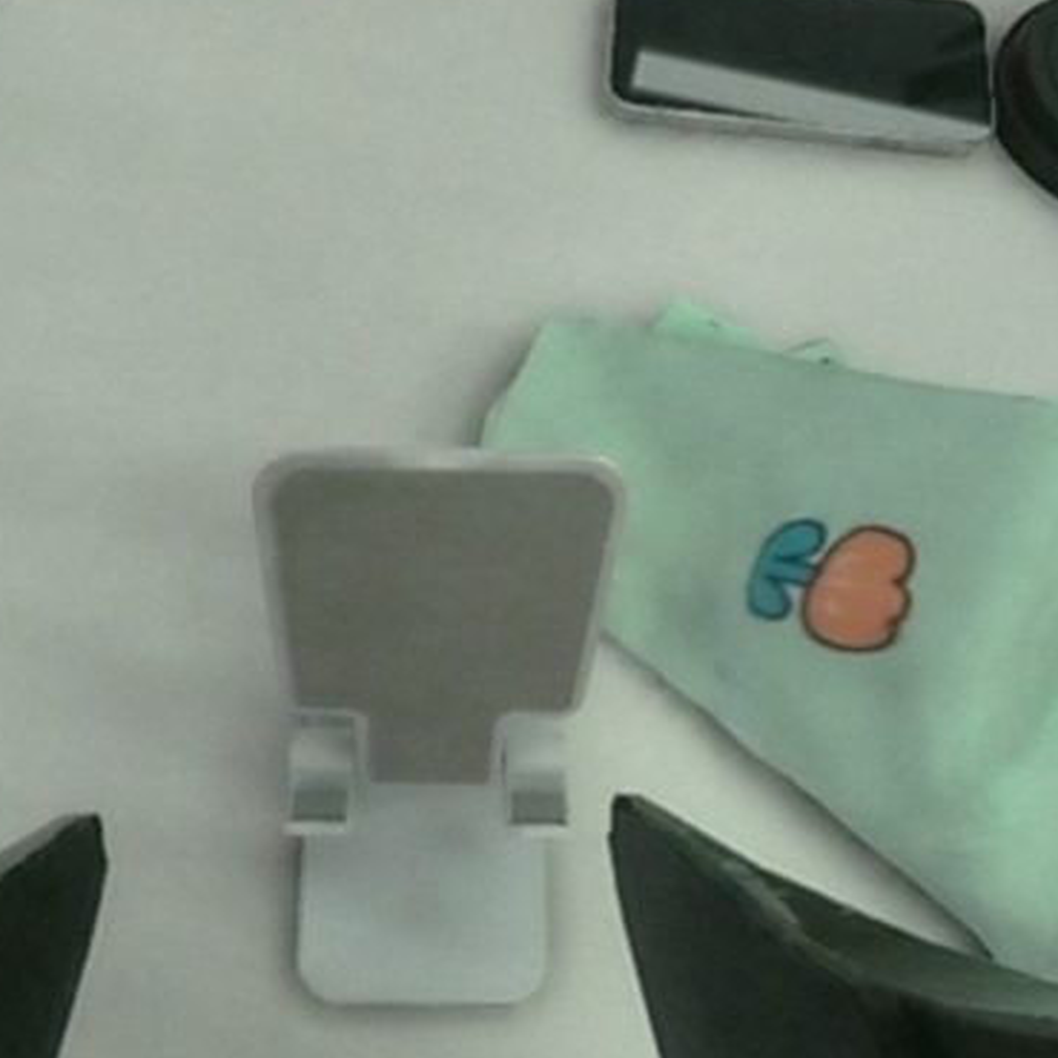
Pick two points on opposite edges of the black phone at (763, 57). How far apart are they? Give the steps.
True size ≈ 14.8 cm
Edges: (605, 41), (991, 81)
Size in pixels = √((991 − 605)² + (81 − 41)²) = 388 px
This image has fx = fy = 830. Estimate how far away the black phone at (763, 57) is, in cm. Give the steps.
Distance from the camera = focal length × true size ÷ size in pixels = 830 × 14.8 ÷ 388 = 31.7 cm
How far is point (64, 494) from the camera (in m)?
0.271
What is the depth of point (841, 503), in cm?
22.2
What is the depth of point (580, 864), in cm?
23.6
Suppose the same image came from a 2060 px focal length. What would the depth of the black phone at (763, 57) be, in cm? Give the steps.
Distance from the camera = focal length × true size ÷ size in pixels = 2060 × 14.8 ÷ 388 = 78.6 cm
